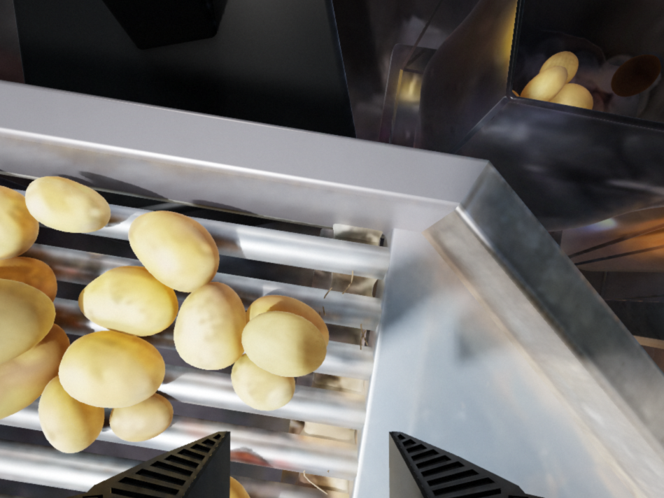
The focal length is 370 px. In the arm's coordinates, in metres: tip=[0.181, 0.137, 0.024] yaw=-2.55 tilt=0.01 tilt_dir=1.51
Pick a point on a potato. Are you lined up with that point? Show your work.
Potato: at (211, 329)
Where the gripper would land: (314, 396)
Error right in the picture: about -0.052 m
Error up in the picture: about 0.045 m
Picture right, in the arm's axes = (cos(yaw), sin(yaw)) = (cos(-2.55), sin(-2.55)) = (-0.830, -0.558)
Picture up, in the arm's axes = (-sin(yaw), cos(yaw)) = (0.558, -0.830)
Move = error right * picture right + error up * picture up = -0.052 * (-0.830, -0.558) + 0.045 * (0.558, -0.830) = (0.068, -0.008) m
Goal = tip + move = (0.181, 0.137) + (0.068, -0.008) = (0.249, 0.129) m
Distance to move = sqrt(0.068^2 + (-0.008)^2) = 0.068 m
Lined up (within 0.02 m)? 0.068 >= 0.02, so no
